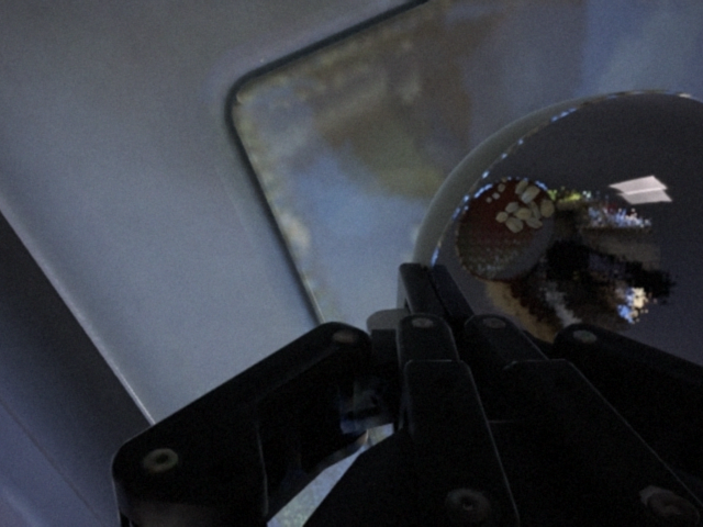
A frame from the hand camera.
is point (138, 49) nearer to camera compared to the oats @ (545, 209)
yes
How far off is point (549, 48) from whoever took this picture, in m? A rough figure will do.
0.23 meters
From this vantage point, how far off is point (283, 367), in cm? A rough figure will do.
11 centimeters
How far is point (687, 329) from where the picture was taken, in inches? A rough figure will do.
8 inches
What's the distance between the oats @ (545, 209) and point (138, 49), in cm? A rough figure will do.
16 centimeters
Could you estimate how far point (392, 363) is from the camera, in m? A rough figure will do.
0.12 meters
